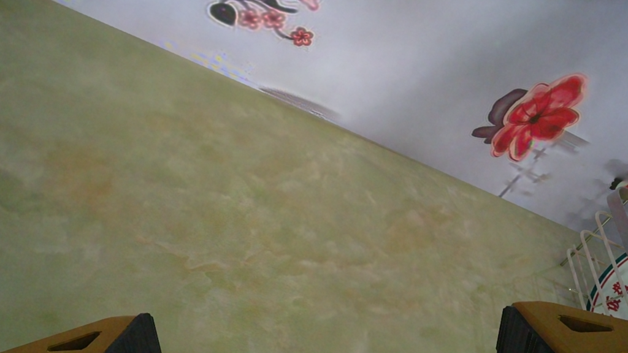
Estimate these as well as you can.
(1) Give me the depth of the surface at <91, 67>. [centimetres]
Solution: 47.2 centimeters
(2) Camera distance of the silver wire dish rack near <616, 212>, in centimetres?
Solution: 53.2 centimeters
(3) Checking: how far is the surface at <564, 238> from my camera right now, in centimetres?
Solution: 66.3 centimeters
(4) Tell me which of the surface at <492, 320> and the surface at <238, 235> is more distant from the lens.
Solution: the surface at <492, 320>
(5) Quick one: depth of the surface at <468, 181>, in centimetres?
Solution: 63.6 centimeters
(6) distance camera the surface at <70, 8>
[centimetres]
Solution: 50.5 centimeters
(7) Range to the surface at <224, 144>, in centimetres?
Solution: 48.9 centimeters
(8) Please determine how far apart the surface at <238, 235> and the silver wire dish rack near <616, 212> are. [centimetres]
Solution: 36.7 centimeters
